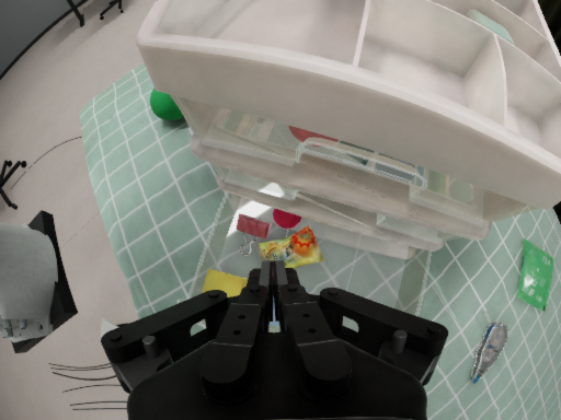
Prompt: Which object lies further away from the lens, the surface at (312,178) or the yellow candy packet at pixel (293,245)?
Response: yellow candy packet at pixel (293,245)

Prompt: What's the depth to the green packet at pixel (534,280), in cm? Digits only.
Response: 22

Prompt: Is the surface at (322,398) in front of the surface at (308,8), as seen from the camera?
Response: Yep.

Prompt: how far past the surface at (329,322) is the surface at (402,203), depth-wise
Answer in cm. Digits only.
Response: 3

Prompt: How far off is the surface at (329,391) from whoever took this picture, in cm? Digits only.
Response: 5

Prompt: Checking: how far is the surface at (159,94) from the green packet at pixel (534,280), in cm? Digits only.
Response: 59

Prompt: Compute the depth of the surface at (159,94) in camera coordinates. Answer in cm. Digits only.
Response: 27

